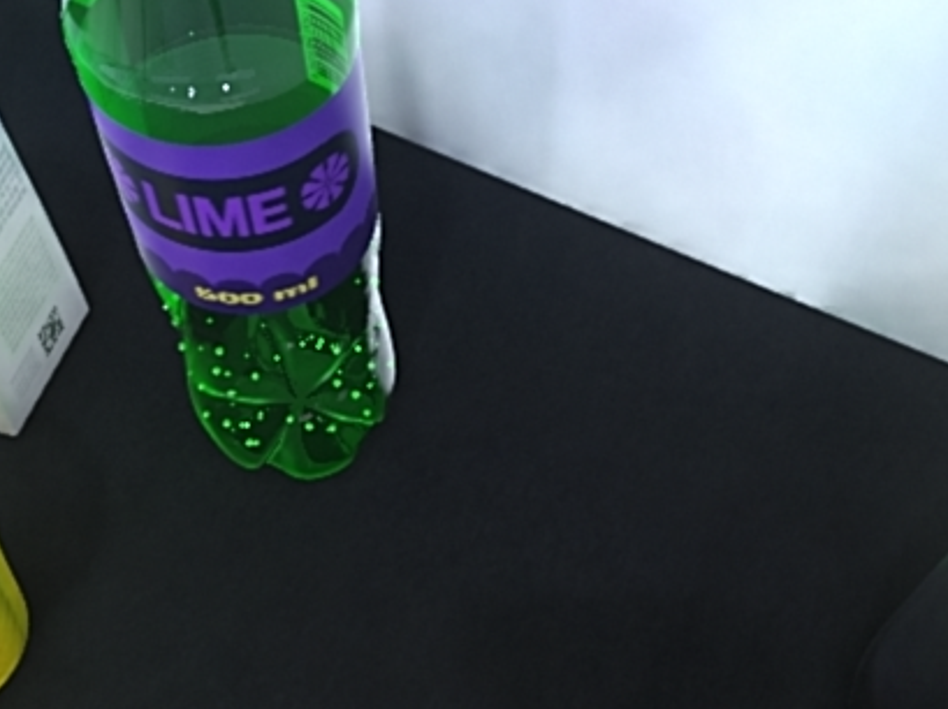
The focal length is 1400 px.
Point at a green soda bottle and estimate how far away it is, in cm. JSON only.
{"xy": [230, 5], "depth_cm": 26.9}
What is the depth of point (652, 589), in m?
0.412
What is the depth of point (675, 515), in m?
0.424
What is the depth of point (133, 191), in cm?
31.5
